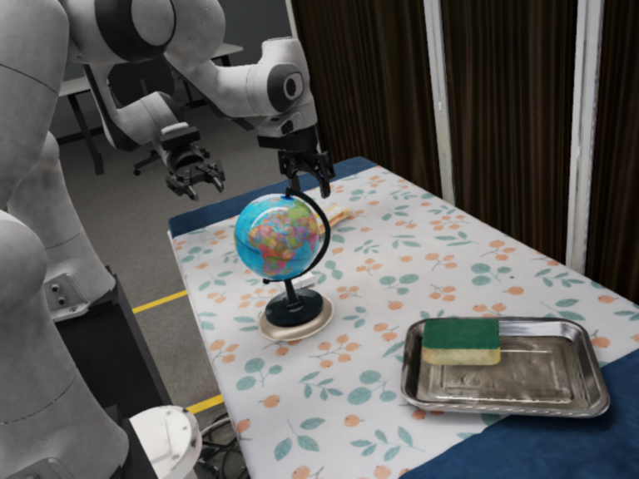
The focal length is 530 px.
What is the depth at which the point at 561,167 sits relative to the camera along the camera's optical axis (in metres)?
1.085

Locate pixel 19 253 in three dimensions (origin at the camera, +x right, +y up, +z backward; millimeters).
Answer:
(-278, -13, -488)

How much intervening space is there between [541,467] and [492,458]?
0.173 feet

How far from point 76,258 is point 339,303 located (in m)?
0.538

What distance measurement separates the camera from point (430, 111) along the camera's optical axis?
1456 mm

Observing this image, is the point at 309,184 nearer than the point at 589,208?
No

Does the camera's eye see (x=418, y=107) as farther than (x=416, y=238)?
Yes

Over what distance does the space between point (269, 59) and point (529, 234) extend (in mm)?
729

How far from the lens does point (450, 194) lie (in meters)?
1.530

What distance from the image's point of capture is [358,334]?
2.804ft

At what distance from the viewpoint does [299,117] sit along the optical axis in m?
1.065

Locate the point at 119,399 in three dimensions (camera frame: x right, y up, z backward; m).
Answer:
(-0.449, -0.359, -1.182)

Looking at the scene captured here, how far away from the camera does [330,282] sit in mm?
1008

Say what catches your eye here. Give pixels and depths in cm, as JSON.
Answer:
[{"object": "blue globe", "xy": [291, 244], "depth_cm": 79.7}, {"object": "silver rectangular metal tray", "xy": [542, 368], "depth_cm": 71.4}, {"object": "round metal plate", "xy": [290, 333], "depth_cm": 87.6}, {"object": "green sponge", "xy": [446, 348], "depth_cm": 74.1}]

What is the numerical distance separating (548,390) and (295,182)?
71.4cm

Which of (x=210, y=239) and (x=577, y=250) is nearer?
(x=577, y=250)

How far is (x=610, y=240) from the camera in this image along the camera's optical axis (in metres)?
1.019

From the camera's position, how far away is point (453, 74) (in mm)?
1338
